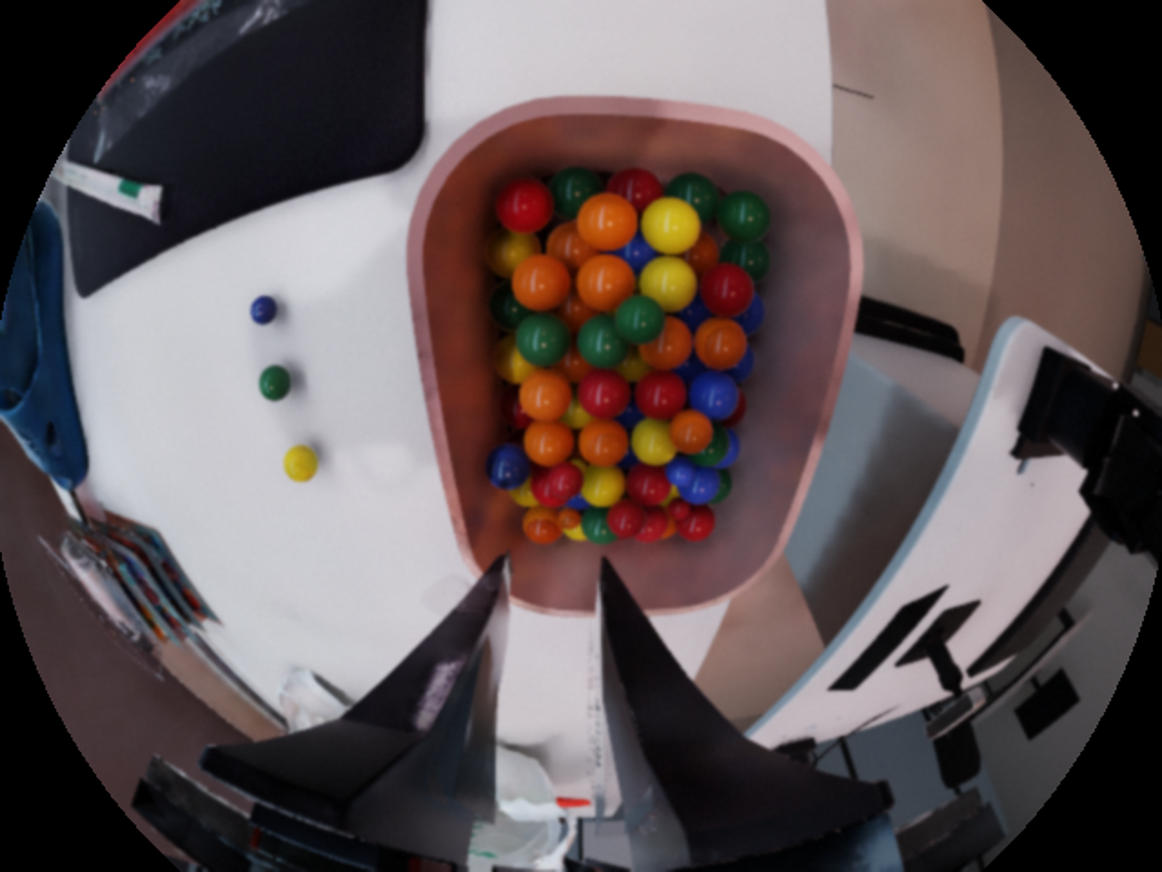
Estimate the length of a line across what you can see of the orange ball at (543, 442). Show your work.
Actual size ≈ 1.6 cm
Opposite edges: (525, 442), (573, 442)
Size in pixels = 573 − 525 = 48 px
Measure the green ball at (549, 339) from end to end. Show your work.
Actual size ≈ 1.7 cm
Opposite edges: (515, 339), (571, 339)
Size in pixels = 571 − 515 = 56 px
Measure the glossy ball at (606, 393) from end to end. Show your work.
Actual size ≈ 1.7 cm
Opposite edges: (577, 393), (630, 393)
Size in pixels = 630 − 577 = 53 px
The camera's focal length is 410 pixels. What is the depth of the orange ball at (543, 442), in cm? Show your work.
Depth = focal length × actual size ÷ size in pixels = 410 × 1.6 ÷ 48 = 13.7 cm
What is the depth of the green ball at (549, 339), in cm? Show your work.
Depth = focal length × actual size ÷ size in pixels = 410 × 1.7 ÷ 56 = 12.4 cm
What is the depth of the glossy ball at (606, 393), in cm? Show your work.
Depth = focal length × actual size ÷ size in pixels = 410 × 1.7 ÷ 53 = 13.2 cm
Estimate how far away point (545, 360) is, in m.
0.121
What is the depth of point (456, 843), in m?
0.051
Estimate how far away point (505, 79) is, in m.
0.101
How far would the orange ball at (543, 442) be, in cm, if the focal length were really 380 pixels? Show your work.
Depth = focal length × actual size ÷ size in pixels = 380 × 1.6 ÷ 48 = 12.7 cm
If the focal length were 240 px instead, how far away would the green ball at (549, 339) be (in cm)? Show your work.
Depth = focal length × actual size ÷ size in pixels = 240 × 1.7 ÷ 56 = 7.3 cm
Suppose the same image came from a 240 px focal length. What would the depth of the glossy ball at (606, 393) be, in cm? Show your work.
Depth = focal length × actual size ÷ size in pixels = 240 × 1.7 ÷ 53 = 7.7 cm
